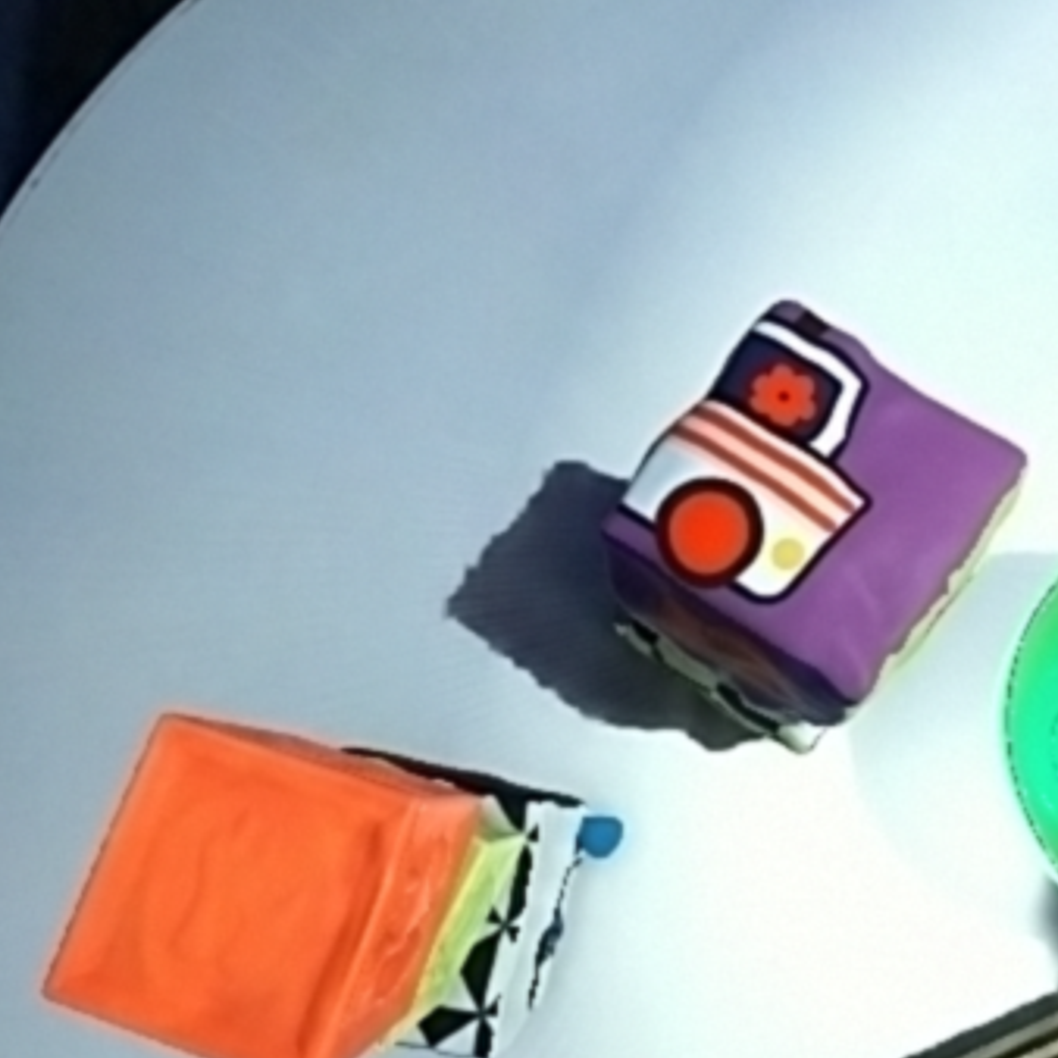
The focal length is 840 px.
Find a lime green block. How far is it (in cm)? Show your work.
Location: (483, 849)
Edges: (411, 1026), (505, 823)
Size in pixels = √((505 − 411)² + (1026 − 823)²) = 224 px
Real size ≈ 6.0 cm
Distance from the camera = focal length × real size / size in pixels = 840 × 6.0 / 224 = 22.5 cm
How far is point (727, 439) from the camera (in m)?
0.199
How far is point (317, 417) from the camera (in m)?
0.380
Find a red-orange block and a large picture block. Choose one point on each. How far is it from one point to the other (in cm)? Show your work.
Red-orange block: at (248, 915), depth ≈ 15.6 cm
Large picture block: at (787, 467), depth ≈ 19.7 cm
Gap across the image ≈ 14.0 cm
Depth gap = 19.7 − 15.6 = 4.1 cm
Distance = √(gap across the image² + depth gap²) = √(14.0² + 4.1²) = 14.6 cm
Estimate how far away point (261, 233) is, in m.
0.400
